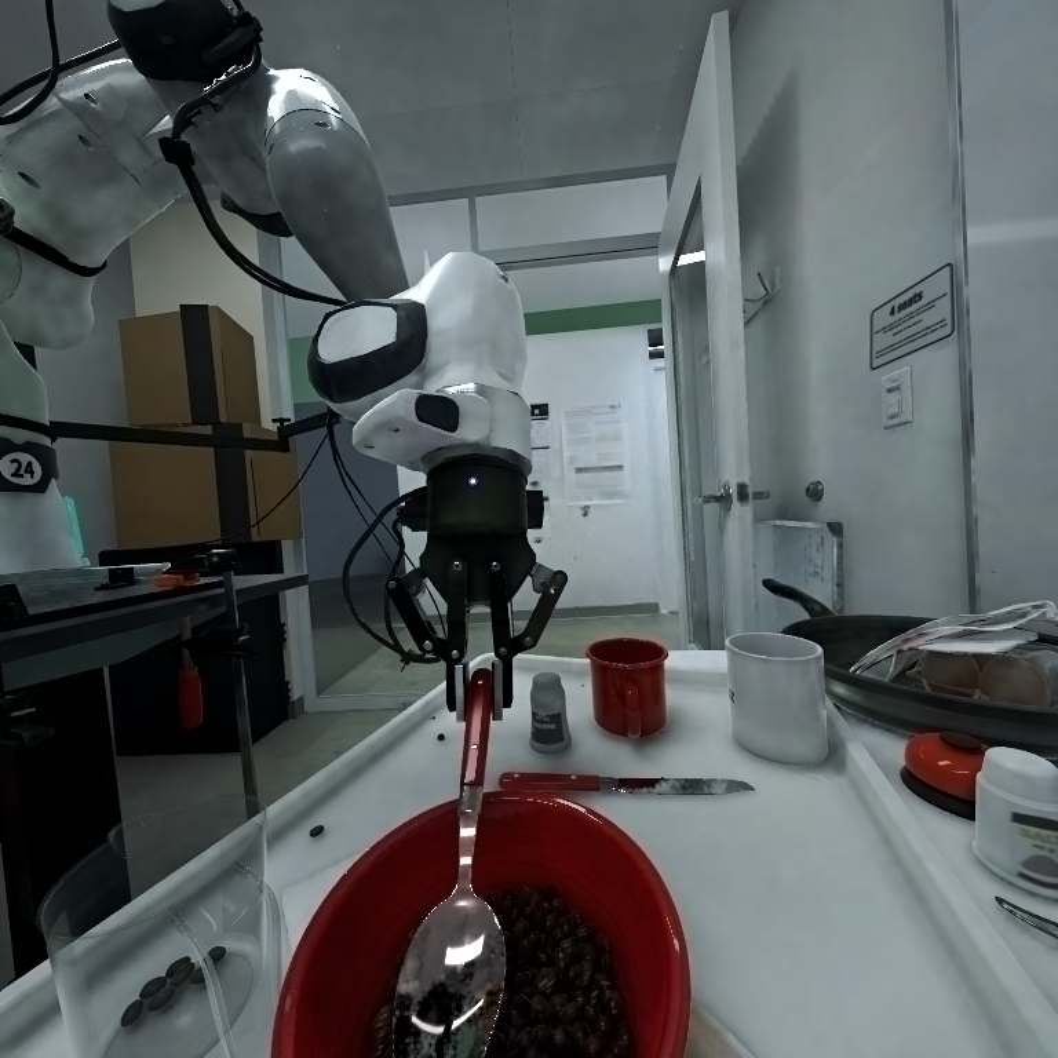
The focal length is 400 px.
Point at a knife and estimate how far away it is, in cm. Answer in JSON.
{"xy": [532, 783], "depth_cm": 34.2}
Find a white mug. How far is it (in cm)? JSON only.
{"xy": [774, 683], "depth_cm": 35.6}
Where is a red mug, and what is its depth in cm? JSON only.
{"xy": [627, 689], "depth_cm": 39.4}
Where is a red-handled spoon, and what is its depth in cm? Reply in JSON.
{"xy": [440, 1002], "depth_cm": 14.8}
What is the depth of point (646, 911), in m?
0.18
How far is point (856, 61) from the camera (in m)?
0.93
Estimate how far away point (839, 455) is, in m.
1.06
